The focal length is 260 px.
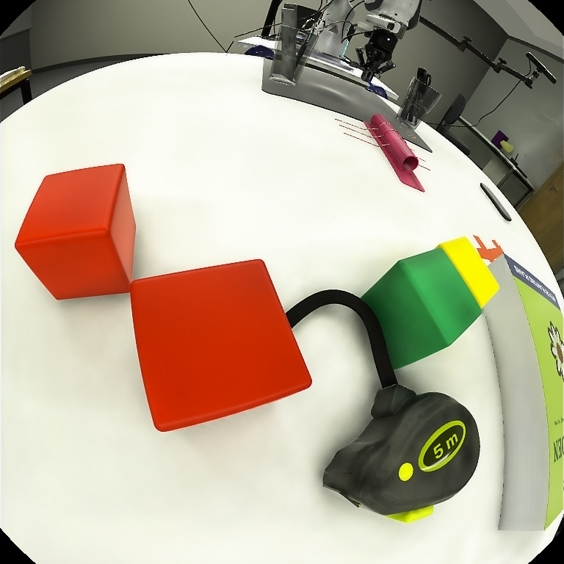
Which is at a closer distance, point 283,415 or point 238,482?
point 238,482

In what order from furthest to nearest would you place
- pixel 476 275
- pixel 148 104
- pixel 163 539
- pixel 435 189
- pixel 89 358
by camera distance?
1. pixel 435 189
2. pixel 148 104
3. pixel 476 275
4. pixel 89 358
5. pixel 163 539

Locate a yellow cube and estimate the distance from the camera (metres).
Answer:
[474, 275], 0.136 metres

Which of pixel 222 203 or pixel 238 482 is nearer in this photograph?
pixel 238 482

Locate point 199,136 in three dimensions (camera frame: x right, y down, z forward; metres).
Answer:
(-0.081, -0.143, 0.217)

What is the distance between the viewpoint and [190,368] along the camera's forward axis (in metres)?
0.067

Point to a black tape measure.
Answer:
[435,432]

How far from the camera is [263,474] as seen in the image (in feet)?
0.309

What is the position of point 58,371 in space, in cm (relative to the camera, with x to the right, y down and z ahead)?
(-11.0, 4.4, 8.8)

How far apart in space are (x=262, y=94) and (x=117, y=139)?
0.251 metres

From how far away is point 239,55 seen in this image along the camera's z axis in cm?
52.0

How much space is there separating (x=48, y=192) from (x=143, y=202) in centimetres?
7.7

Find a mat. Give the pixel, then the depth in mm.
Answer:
(343, 103), 415 mm

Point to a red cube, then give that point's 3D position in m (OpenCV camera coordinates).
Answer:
(72, 208), at (-0.090, -0.032, 0.081)

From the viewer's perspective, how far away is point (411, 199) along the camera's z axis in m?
0.266

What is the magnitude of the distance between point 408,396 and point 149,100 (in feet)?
1.318

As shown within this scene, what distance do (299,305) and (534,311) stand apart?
0.750 ft

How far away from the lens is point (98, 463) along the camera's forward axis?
0.242ft

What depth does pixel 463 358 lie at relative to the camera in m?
0.163

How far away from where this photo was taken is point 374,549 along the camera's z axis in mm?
78

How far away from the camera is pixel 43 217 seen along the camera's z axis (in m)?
0.075

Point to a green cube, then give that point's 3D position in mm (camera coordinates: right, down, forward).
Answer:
(446,308), at (82, 13, 110)
